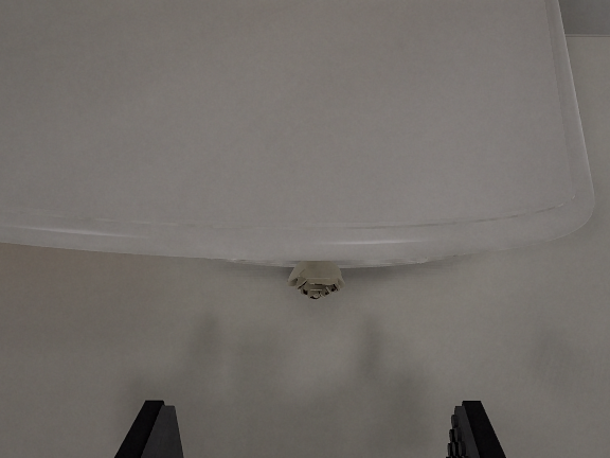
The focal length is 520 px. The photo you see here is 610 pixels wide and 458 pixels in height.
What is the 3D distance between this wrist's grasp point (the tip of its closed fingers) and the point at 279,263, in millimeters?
110

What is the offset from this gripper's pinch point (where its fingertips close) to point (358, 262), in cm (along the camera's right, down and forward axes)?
(2.3, -3.2, 10.2)

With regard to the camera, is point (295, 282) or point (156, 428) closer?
point (156, 428)

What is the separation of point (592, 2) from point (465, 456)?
333mm

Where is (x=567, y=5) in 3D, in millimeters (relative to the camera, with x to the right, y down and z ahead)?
(175, -149, 335)

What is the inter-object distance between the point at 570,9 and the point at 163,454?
0.36m

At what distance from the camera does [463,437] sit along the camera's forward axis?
0.387 feet

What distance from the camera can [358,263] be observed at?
0.797 feet

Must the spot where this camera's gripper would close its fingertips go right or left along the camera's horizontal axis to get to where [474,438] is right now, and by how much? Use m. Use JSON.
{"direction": "right", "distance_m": 0.036}

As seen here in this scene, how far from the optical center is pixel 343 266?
0.834 feet

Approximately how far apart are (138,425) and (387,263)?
0.15 metres

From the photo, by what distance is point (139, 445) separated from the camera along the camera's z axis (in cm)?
11.7

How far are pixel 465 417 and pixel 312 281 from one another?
10.0cm

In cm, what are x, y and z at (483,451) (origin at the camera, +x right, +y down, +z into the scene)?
(4.0, 4.9, 11.2)

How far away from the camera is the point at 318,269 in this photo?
8.37 inches

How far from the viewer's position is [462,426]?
119 mm

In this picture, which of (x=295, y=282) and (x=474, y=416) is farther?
(x=295, y=282)

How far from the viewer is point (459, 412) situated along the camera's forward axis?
0.404ft

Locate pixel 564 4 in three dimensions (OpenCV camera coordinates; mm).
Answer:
(174, -149, 334)

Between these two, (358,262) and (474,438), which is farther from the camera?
(358,262)

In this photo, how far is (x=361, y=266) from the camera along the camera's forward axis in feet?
0.83

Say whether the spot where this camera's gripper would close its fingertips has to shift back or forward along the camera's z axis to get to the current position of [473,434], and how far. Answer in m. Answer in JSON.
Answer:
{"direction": "back", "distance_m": 0.024}

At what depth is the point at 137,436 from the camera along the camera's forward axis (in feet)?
0.39
